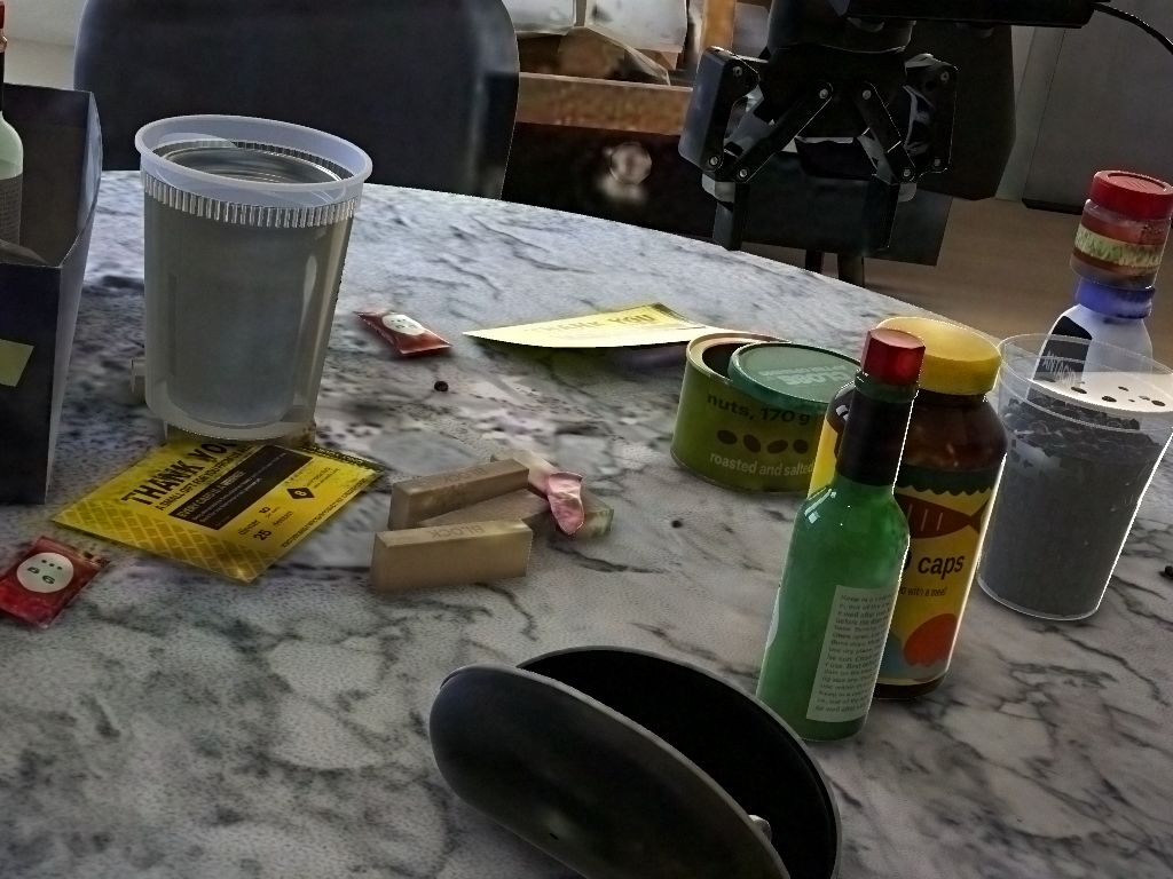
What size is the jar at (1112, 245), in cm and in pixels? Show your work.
Actual size ≈ 4.5 cm
Opposite edges: (1075, 237), (1161, 257)
Apparent size = √((1161 − 1075)² + (257 − 237)²) = 88 px
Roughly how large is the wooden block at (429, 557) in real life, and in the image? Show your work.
Actual size ≈ 7.7 cm
Opposite edges: (371, 563), (530, 547)
Apparent size = √((530 − 371)² + (563 − 547)²) = 160 px
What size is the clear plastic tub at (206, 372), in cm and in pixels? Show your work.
Actual size ≈ 17.0 cm
Opposite edges: (253, 118), (253, 439)
Apparent size = 439 − 118 = 321 px
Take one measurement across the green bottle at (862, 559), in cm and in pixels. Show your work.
Actual size ≈ 4.8 cm
Opposite edges: (789, 543), (903, 569)
Apparent size = √((903 − 789)² + (569 − 543)²) = 117 px
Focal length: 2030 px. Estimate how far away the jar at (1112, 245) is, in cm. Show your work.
Distance = focal length × actual size ÷ apparent size = 2030 × 4.5 ÷ 88 = 103.8 cm
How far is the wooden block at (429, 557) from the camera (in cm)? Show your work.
Distance = focal length × actual size ÷ apparent size = 2030 × 7.7 ÷ 160 = 97.7 cm
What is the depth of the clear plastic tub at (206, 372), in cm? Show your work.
Distance = focal length × actual size ÷ apparent size = 2030 × 17.0 ÷ 321 = 107.5 cm
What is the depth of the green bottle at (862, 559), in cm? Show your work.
Distance = focal length × actual size ÷ apparent size = 2030 × 4.8 ÷ 117 = 83.3 cm
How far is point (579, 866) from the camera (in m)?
0.713
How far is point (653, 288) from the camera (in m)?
1.385
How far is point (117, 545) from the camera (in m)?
0.926
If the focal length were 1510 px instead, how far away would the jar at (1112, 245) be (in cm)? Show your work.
Distance = focal length × actual size ÷ apparent size = 1510 × 4.5 ÷ 88 = 77.2 cm
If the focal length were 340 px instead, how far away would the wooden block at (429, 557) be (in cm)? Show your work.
Distance = focal length × actual size ÷ apparent size = 340 × 7.7 ÷ 160 = 16.4 cm
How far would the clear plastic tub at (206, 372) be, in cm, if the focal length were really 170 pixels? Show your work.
Distance = focal length × actual size ÷ apparent size = 170 × 17.0 ÷ 321 = 9.0 cm
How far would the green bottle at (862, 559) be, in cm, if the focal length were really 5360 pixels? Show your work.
Distance = focal length × actual size ÷ apparent size = 5360 × 4.8 ÷ 117 = 219.9 cm
